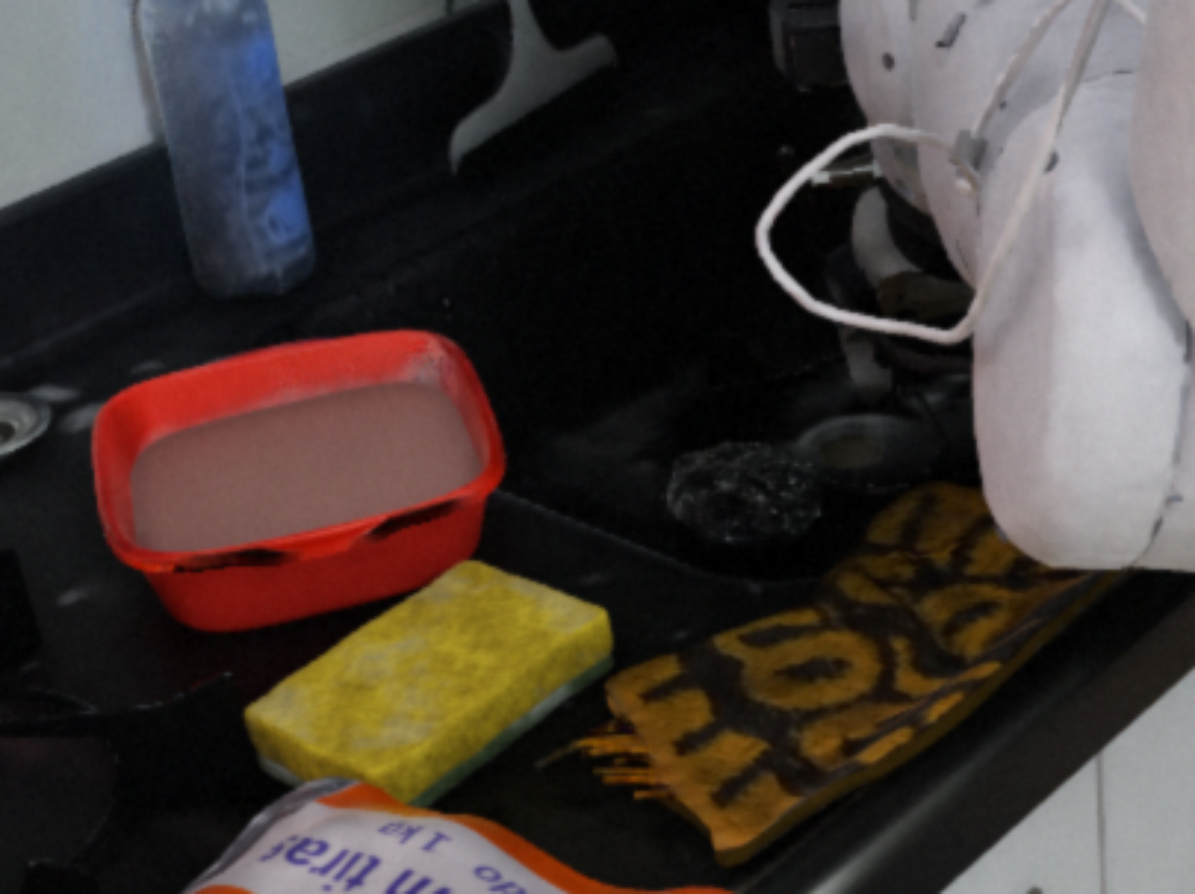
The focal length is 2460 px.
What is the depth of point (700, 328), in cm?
119.9
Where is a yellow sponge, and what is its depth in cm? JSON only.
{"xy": [482, 656], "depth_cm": 77.7}
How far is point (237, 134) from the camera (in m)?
1.03
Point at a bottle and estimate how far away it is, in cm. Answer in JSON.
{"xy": [246, 154], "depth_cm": 103.8}
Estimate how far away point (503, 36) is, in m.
1.21
